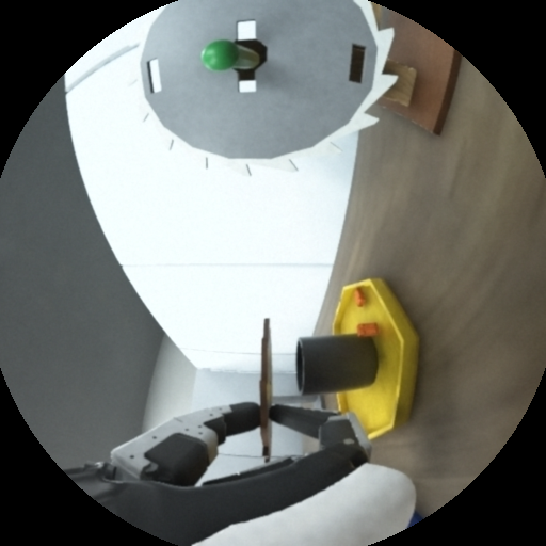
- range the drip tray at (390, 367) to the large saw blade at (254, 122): 210 mm
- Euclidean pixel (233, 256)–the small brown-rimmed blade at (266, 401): 271 mm
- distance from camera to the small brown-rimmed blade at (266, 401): 98 mm
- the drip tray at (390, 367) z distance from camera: 140 mm
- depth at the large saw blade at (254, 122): 90 mm
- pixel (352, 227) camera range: 249 mm
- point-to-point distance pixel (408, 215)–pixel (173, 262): 372 mm
